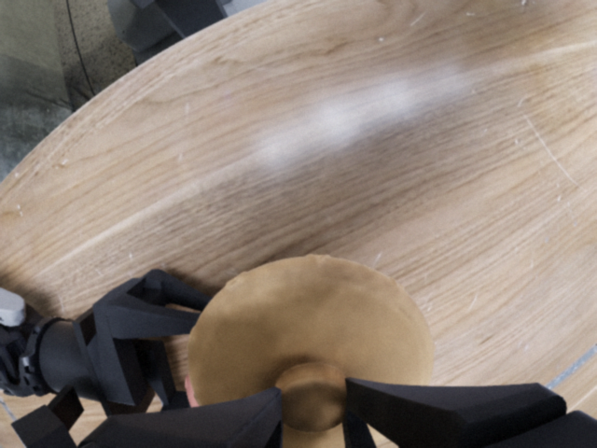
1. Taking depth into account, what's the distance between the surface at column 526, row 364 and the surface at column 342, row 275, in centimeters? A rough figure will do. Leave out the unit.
30
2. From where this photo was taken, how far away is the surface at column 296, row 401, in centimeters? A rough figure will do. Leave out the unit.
9
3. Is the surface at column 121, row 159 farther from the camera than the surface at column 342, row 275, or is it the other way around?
surface at column 121, row 159
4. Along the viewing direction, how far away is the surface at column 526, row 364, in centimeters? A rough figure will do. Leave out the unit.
23
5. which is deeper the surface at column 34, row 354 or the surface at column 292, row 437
surface at column 34, row 354
